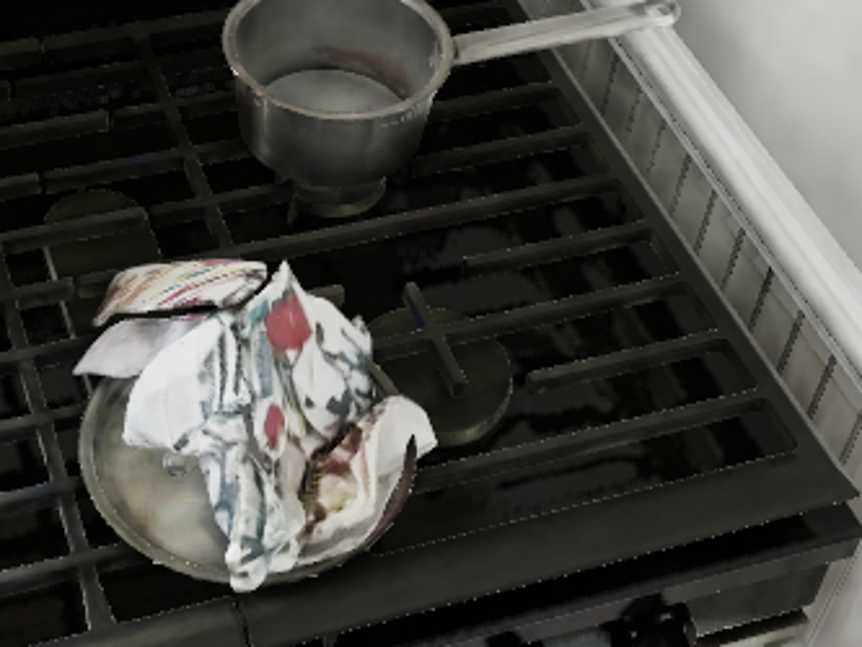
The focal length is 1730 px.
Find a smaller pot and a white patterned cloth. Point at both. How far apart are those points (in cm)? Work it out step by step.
Smaller pot: at (298, 60), depth: about 126.0 cm
White patterned cloth: at (210, 373), depth: about 94.3 cm
Offset in the image plane: about 19.5 cm
Depth offset = 126.0 - 94.3 = 31.7 cm
Total distance = sqrt(offset in the image plane^2 + depth offset^2) = sqrt(19.5^2 + 31.7^2) = 37.2 cm
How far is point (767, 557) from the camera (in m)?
1.02
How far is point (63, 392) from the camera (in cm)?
112.1
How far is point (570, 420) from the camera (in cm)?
112.2
